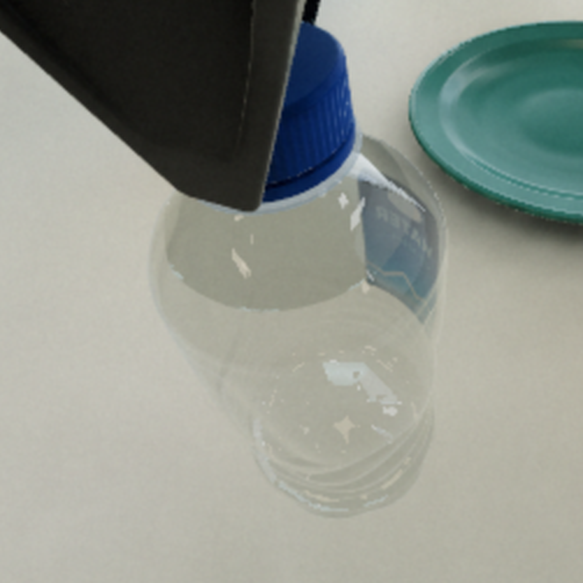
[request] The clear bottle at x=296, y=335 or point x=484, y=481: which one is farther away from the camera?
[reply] point x=484, y=481
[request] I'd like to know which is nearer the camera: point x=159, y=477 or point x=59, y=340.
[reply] point x=159, y=477
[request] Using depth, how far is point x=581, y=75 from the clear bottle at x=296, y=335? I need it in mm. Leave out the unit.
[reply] 297
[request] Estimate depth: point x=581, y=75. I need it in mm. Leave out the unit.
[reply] 297
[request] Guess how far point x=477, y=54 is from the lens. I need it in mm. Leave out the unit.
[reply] 311
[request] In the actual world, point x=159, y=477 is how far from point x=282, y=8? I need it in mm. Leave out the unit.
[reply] 192
